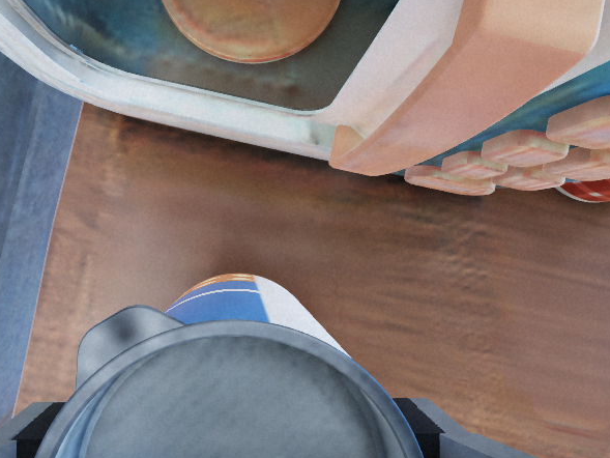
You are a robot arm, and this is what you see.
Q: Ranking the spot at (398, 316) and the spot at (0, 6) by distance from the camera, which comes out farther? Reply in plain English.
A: the spot at (398, 316)
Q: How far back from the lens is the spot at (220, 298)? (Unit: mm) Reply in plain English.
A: Depth: 73 mm.
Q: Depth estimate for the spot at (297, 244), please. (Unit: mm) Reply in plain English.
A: Close to 169 mm.
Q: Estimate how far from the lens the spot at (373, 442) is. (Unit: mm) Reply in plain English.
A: Estimated at 66 mm.
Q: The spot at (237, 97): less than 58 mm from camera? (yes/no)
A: No
